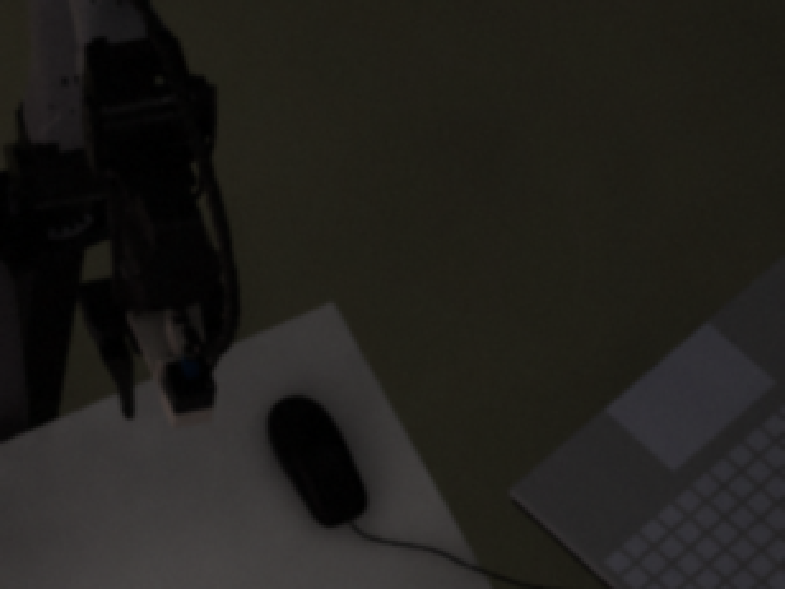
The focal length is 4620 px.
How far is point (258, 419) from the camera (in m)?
3.619
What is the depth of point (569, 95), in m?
4.556
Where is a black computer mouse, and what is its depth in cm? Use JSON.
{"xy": [304, 465], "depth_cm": 357.3}
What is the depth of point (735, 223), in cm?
451.5
